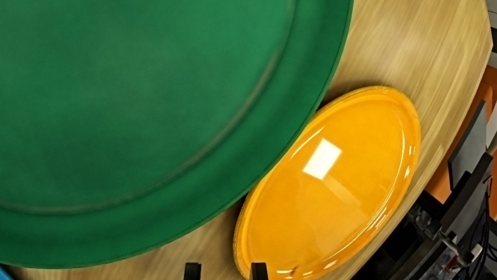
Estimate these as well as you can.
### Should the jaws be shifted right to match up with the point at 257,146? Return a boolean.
true

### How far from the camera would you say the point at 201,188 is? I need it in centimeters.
~9.3cm

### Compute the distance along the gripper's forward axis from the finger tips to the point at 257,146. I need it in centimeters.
~1.2cm

